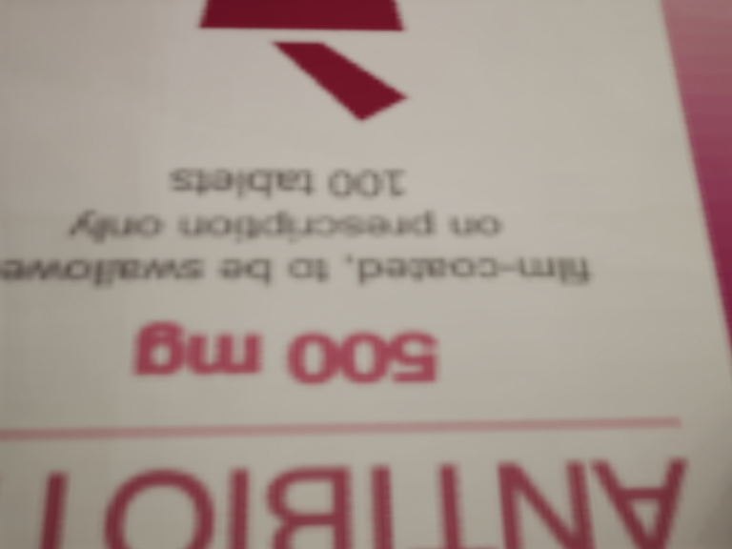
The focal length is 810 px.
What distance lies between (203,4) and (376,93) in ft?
0.052

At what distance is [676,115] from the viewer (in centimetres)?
6.4

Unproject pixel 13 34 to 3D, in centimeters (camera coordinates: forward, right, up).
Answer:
(6.2, -2.7, 1.8)

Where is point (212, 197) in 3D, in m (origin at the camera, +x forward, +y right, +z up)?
(0.058, -0.011, 0.006)

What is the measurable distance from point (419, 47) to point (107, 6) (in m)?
0.025

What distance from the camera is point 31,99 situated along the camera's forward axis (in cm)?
6.0

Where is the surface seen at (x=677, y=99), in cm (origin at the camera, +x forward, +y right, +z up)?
(6.4, 2.5, 1.4)

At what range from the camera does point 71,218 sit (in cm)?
5.7

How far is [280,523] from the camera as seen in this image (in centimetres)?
5.0

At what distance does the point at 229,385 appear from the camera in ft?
0.175

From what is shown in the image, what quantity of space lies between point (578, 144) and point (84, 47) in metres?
0.039

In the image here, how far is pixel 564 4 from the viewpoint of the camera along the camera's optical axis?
0.219 ft

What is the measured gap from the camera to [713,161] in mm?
62

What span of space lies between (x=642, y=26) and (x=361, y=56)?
0.024 metres

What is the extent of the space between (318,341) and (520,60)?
2.8 centimetres

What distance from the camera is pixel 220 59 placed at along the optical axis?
0.063m

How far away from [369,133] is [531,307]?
1.8 cm

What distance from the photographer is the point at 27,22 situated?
6.3cm
